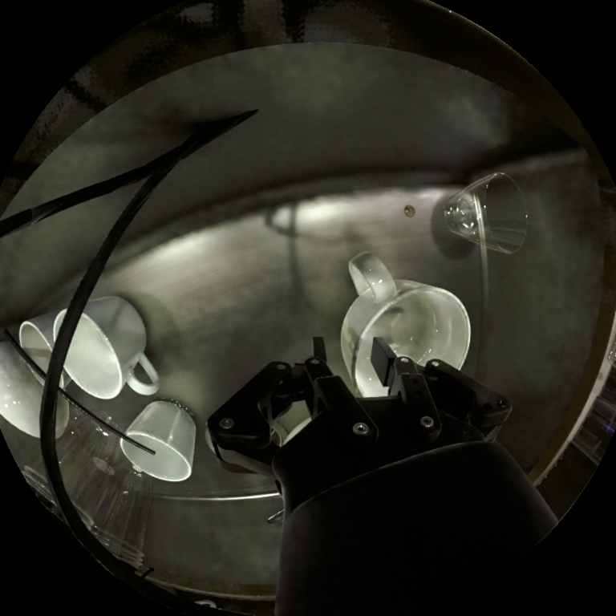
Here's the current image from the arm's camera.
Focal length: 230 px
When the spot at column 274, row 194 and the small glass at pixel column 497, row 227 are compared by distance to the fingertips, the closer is the spot at column 274, row 194.
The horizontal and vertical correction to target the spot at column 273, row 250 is 61mm left and 72mm up.
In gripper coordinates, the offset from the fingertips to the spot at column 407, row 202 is 70mm right, 124mm up and 63mm forward.
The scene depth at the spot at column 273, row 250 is 195mm.
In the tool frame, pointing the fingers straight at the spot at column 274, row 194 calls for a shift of 58mm left and 121mm up.
